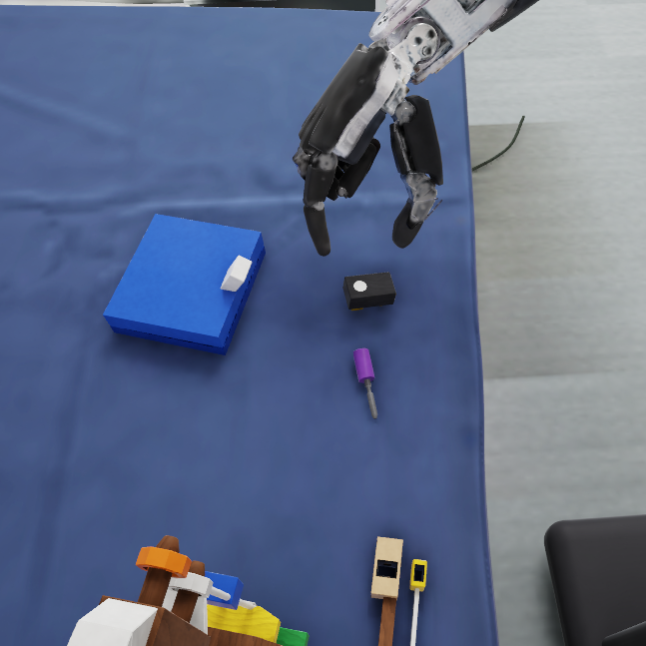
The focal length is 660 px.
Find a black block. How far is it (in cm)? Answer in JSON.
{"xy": [361, 294], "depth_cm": 54.6}
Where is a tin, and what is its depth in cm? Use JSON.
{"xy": [189, 309], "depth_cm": 53.9}
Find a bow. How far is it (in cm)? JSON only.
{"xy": [392, 550], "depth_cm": 45.5}
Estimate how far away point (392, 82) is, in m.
0.484
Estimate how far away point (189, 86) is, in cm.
72.5
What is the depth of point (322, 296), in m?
0.583
